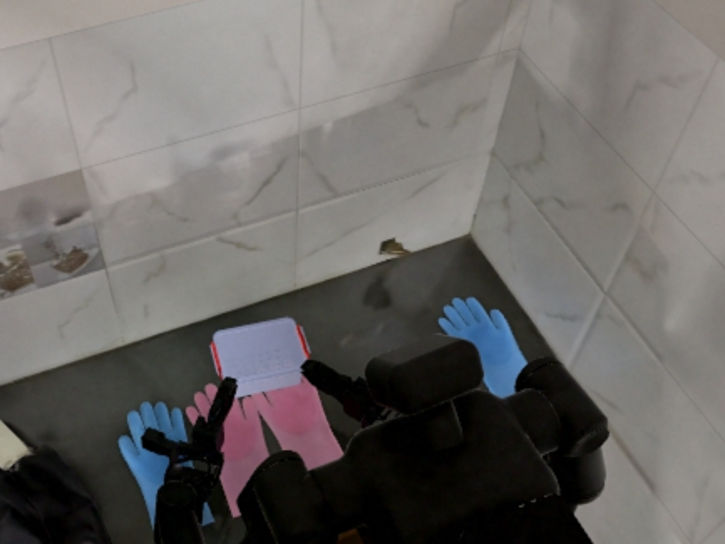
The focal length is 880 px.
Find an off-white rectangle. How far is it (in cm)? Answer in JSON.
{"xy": [4, 444], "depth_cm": 194.9}
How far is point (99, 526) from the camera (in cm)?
184.1
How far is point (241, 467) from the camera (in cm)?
192.0
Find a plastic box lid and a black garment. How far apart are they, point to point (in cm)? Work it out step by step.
Plastic box lid: at (245, 359), depth ≈ 195.8 cm
Black garment: at (86, 531), depth ≈ 182.1 cm
Difference across the image ≈ 47.7 cm
Depth difference = 195.8 - 182.1 = 13.7 cm
Straight-line distance = √(difference across the image² + depth difference²) = √(47.7² + 13.7²) = 49.6 cm
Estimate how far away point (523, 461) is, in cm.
122.5
